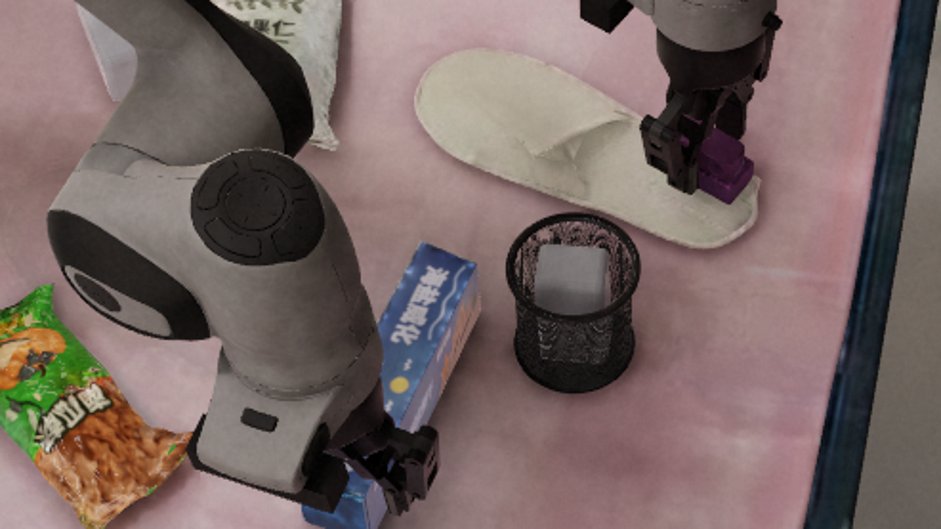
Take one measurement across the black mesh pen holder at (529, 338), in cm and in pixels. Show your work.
Real span ≈ 12.6 cm
Edges: (573, 212), (573, 392)
Span in the image = 392 − 212 = 180 px
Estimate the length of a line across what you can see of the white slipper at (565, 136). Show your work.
Real span ≈ 27.3 cm
Edges: (421, 79), (757, 213)
Span in the image = √((757 − 421)² + (213 − 79)²) = 362 px
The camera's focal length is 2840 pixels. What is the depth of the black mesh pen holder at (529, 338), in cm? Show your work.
Depth = focal length × real span / span in the image = 2840 × 12.6 / 180 = 198.8 cm
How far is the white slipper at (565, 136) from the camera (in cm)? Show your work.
Depth = focal length × real span / span in the image = 2840 × 27.3 / 362 = 214.2 cm
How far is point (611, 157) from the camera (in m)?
2.073
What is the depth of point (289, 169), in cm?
152.3
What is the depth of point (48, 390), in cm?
192.6
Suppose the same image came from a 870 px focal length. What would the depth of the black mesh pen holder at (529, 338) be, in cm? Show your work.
Depth = focal length × real span / span in the image = 870 × 12.6 / 180 = 60.9 cm
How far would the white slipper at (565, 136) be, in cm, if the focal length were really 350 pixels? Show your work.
Depth = focal length × real span / span in the image = 350 × 27.3 / 362 = 26.4 cm
